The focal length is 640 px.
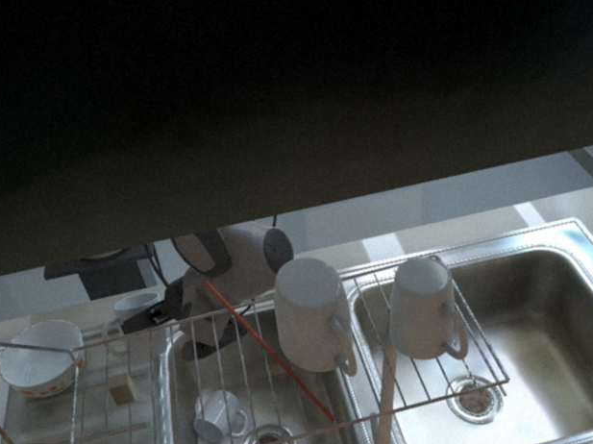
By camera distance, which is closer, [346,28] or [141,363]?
[346,28]

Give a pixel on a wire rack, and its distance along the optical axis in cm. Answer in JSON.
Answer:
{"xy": [149, 331], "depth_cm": 79.8}

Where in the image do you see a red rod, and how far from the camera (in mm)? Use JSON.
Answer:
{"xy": [208, 284], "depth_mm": 839}

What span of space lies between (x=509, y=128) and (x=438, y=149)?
54 millimetres

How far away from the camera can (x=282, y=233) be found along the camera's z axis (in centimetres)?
90.0

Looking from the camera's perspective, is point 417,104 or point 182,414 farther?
point 182,414

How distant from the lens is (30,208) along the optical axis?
0.42 metres

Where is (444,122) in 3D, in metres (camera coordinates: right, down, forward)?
(0.105, -0.070, 0.449)

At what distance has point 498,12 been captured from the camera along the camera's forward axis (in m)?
0.40

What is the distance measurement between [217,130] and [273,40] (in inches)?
2.73

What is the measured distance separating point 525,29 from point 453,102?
0.06 m

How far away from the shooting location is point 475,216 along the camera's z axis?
4.428 ft

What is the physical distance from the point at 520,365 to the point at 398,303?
693mm

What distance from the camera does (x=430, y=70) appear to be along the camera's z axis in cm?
42.0

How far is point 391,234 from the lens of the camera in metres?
1.33

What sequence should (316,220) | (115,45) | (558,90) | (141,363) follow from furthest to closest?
1. (316,220)
2. (141,363)
3. (558,90)
4. (115,45)

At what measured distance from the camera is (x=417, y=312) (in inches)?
26.43

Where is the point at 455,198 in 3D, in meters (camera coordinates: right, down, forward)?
(0.647, -0.096, 2.597)

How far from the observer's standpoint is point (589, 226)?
50.84 inches
